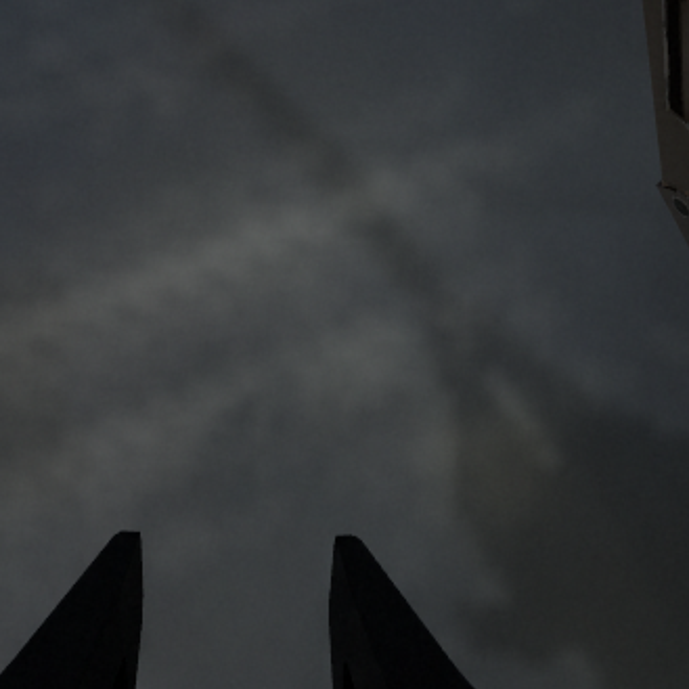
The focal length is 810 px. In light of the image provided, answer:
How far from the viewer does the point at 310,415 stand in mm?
312

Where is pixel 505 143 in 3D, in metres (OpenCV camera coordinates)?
(0.062, -0.080, 0.318)

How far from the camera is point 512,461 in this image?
1.055ft

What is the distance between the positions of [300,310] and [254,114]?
7.9cm

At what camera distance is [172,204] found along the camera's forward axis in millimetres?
303

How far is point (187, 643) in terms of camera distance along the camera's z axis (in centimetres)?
30.9

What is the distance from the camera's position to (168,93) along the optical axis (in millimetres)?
301

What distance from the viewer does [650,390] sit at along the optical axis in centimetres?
32.7

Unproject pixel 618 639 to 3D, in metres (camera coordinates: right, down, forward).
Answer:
(0.099, 0.106, 0.328)

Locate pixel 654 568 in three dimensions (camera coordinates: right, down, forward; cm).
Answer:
(11.3, 8.0, 32.9)

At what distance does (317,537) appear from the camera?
31.4cm

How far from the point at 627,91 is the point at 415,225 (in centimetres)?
10.1

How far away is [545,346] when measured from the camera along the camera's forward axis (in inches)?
12.68

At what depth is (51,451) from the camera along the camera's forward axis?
0.30m
